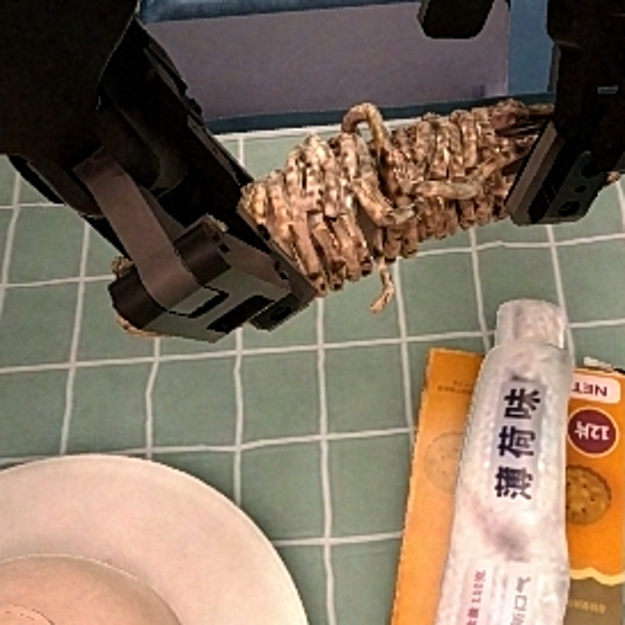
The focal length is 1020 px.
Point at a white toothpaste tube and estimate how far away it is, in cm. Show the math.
Location: (495, 527)
Edges: (448, 546), (567, 555)
Apparent span = sqrt((567 - 448)**2 + (555 - 546)**2) = 119 px
Real span ~ 4.5 cm
Depth = focal length * real span / apparent span = 1020 * 4.5 / 119 = 38.6 cm
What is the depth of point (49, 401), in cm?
47.1
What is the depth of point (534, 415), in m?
0.405
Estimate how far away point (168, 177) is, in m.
0.233
